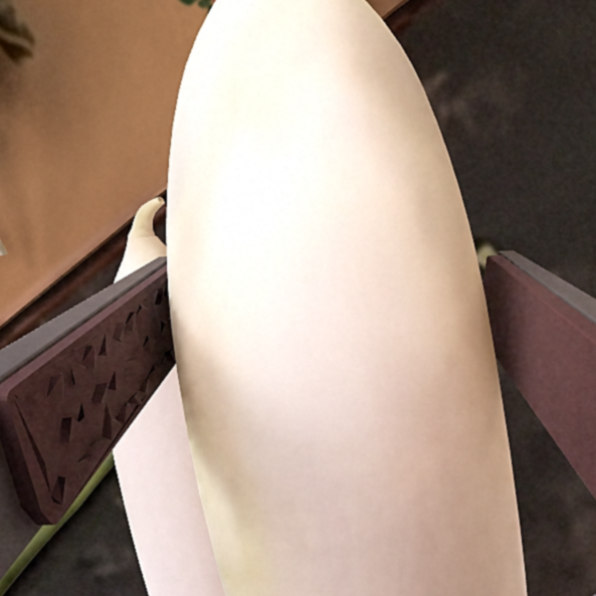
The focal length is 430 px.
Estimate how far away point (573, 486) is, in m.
0.23
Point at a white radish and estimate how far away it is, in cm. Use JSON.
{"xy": [274, 204], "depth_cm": 6.2}
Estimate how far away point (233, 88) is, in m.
0.07
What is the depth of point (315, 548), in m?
0.07
